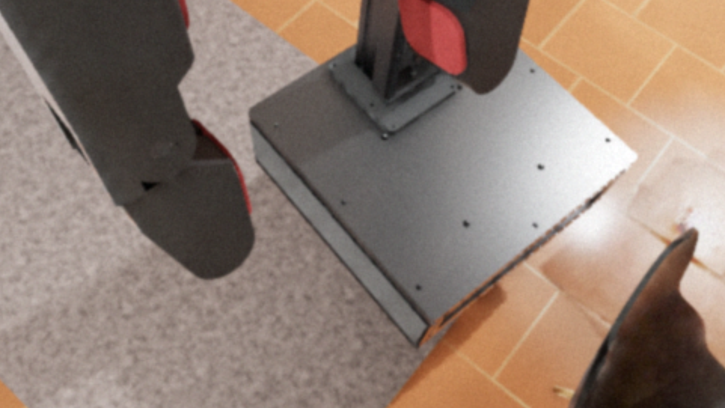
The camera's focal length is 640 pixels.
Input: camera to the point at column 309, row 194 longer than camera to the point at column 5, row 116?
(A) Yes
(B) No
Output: (B) No
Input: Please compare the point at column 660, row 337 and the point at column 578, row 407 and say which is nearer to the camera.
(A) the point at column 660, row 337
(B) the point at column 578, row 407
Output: (B) the point at column 578, row 407
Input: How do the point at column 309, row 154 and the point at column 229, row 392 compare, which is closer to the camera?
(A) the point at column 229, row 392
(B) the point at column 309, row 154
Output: (B) the point at column 309, row 154
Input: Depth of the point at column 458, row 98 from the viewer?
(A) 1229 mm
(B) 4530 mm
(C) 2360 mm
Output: (A) 1229 mm
